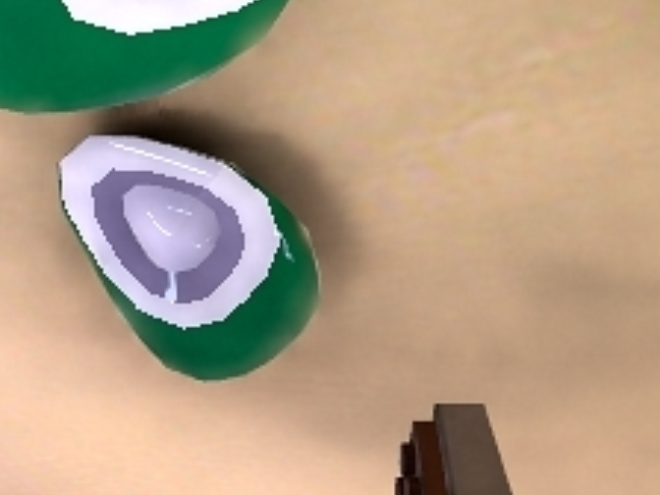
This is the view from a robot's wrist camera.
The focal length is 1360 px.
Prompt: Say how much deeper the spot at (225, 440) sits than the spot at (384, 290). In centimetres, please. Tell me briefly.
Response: 3.0 cm farther.

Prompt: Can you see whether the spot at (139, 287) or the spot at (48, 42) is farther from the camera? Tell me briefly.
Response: Looks like the spot at (139, 287).

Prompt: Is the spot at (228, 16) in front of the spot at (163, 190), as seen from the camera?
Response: Yep.

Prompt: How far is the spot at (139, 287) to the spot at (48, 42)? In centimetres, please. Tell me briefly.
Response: Around 3.6 cm.

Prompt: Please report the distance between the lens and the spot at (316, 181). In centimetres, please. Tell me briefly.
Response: 13.4 cm.

